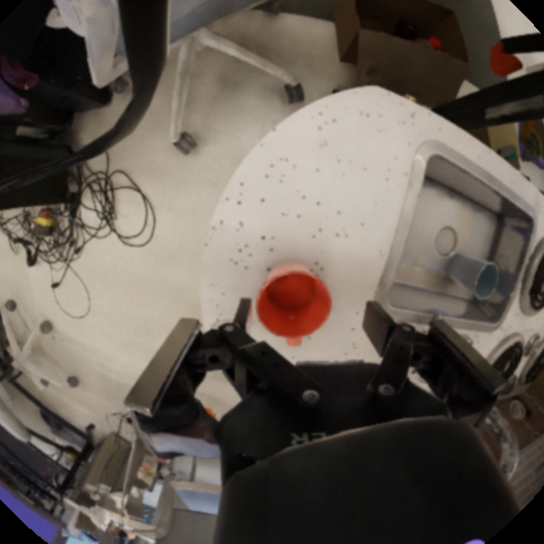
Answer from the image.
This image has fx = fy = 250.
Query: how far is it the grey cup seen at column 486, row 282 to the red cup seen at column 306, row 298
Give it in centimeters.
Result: 25.9 cm.
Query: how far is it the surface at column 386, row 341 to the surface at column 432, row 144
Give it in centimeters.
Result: 18.5 cm.
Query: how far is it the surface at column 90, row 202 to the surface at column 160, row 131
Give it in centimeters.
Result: 38.2 cm.
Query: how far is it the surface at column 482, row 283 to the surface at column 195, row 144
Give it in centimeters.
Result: 74.9 cm.
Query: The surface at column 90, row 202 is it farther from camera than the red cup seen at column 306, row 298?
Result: Yes.
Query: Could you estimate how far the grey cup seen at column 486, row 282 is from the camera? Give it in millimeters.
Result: 243 mm.
